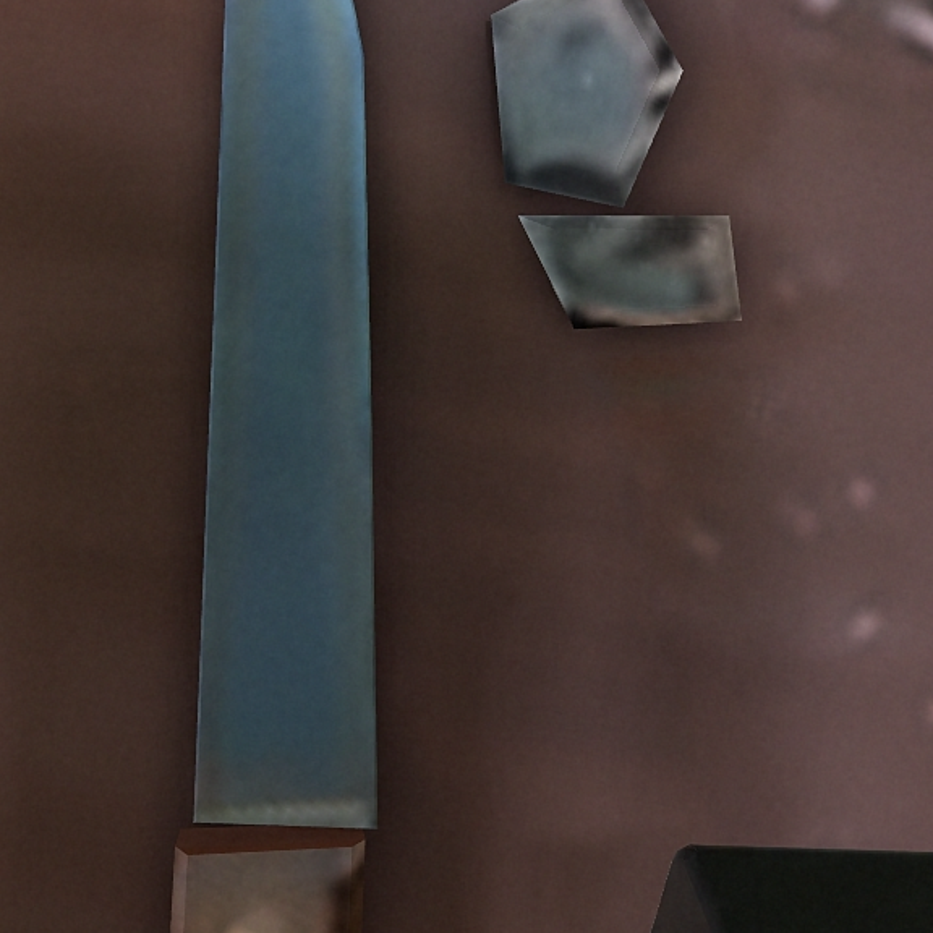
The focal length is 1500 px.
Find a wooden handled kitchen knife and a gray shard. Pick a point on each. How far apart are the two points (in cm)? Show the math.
Wooden handled kitchen knife: at (316, 749), depth ~ 15.7 cm
Gray shard: at (596, 128), depth ~ 17.4 cm
Offset across the image ~ 7.6 cm
Depth offset = 17.4 - 15.7 = 1.7 cm
Total distance = sqrt(offset across the image**2 + depth offset**2) = sqrt(7.6**2 + 1.7**2) = 7.8 cm
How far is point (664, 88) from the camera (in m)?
0.175
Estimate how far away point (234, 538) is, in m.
0.158
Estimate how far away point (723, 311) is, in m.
0.176
